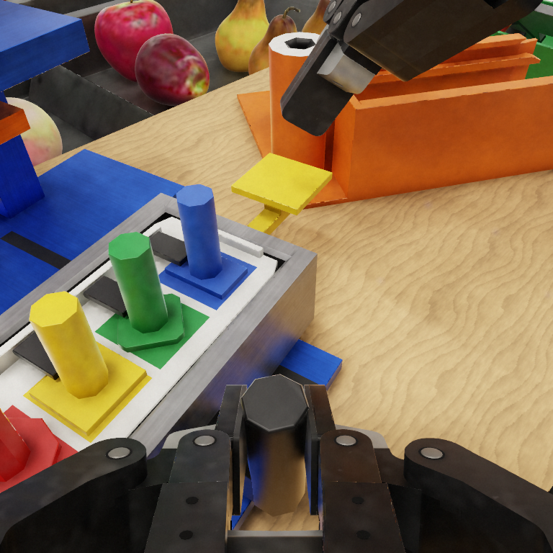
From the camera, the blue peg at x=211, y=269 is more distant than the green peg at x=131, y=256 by 4.1 cm.
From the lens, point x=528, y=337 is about 24.6 cm away.
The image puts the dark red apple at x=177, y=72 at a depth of 55.9 cm.
